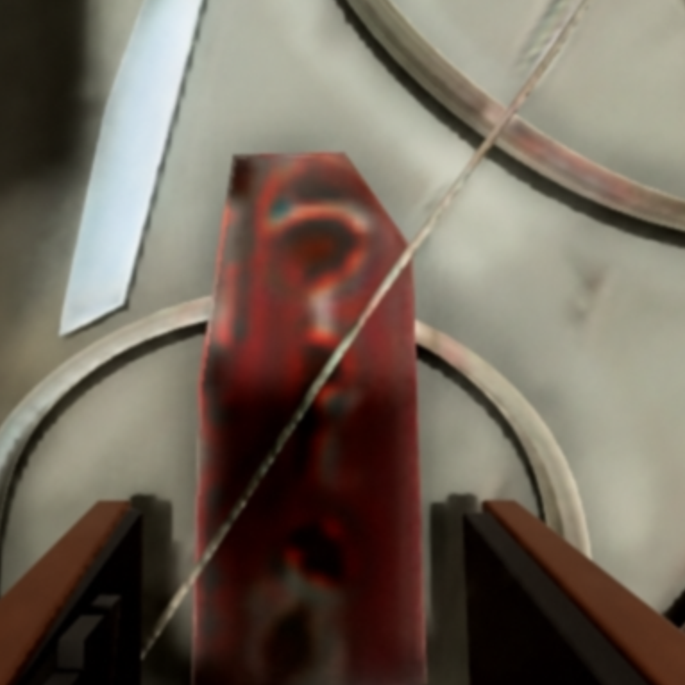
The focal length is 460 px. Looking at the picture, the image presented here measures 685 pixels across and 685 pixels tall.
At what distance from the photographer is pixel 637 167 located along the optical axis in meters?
0.08

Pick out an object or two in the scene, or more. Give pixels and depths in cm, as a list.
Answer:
- thin ring (487, 115): 6.4 cm
- dark red strip (353, 549): 7.4 cm

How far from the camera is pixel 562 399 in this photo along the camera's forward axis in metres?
0.08

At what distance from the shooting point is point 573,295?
7.9cm

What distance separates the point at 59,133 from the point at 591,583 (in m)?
0.09

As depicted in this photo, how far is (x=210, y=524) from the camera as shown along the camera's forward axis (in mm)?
71

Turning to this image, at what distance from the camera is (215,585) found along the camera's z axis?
2.89 inches

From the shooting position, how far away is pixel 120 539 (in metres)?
0.05

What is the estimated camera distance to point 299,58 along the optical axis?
0.06m

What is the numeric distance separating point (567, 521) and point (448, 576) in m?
0.02

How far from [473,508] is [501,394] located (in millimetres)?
21

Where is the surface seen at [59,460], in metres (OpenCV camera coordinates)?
(-0.045, 0.016, 0.072)

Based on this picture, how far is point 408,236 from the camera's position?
0.07 m

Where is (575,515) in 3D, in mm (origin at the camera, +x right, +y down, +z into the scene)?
(30, 20, 77)

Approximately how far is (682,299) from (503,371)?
30 mm
